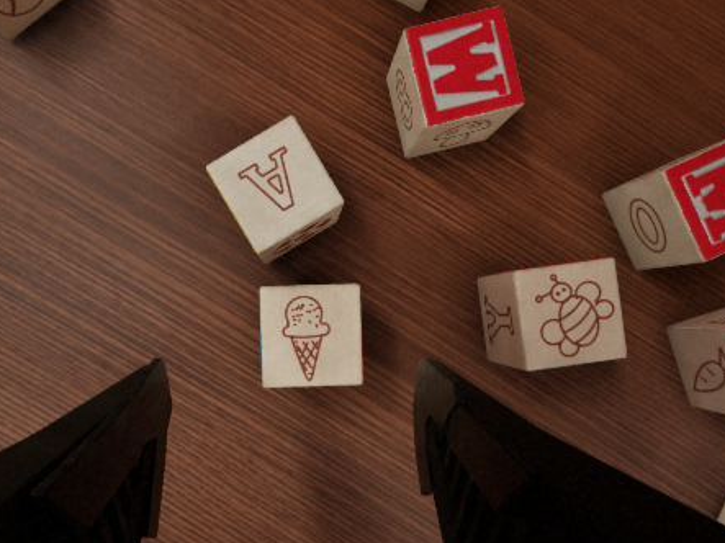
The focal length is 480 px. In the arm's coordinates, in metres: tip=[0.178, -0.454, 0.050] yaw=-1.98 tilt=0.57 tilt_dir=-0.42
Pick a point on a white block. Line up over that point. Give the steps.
White block: pixel (310, 354)
Where the gripper would land: (295, 364)
Error right in the picture ≈ 0.004 m
Error up in the picture ≈ 0.003 m
Picture right, in the arm's axes = (cos(yaw), sin(yaw)) = (cos(-1.98), sin(-1.98)) = (-0.398, -0.917)
Picture up, in the arm's axes = (-sin(yaw), cos(yaw)) = (0.917, -0.398)
Move = error right · picture right + error up · picture up = 0.004 · (-0.398, -0.917) + 0.003 · (0.917, -0.398) = (0.001, -0.005) m
Target = tip + move = (0.178, -0.454) + (0.001, -0.005) = (0.179, -0.459) m
Length of the move = √(0.001² + (-0.005)²) = 0.005 m
Already lined up (within 0.02 m)? 0.005 < 0.02, so yes
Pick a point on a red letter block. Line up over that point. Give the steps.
Red letter block: pixel (457, 103)
Where the gripper would land: (295, 364)
Error right in the picture ≈ 0.049 m
Error up in the picture ≈ 0.077 m
Picture right, in the arm's axes = (cos(yaw), sin(yaw)) = (cos(-1.98), sin(-1.98)) = (-0.398, -0.917)
Picture up, in the arm's axes = (-sin(yaw), cos(yaw)) = (0.917, -0.398)
Move = error right · picture right + error up · picture up = 0.049 · (-0.398, -0.917) + 0.077 · (0.917, -0.398) = (0.051, -0.076) m
Target = tip + move = (0.178, -0.454) + (0.051, -0.076) = (0.229, -0.530) m
Length of the move = √(0.051² + (-0.076)²) = 0.092 m
Already lined up (within 0.02 m)? 0.092 ≥ 0.02, so no
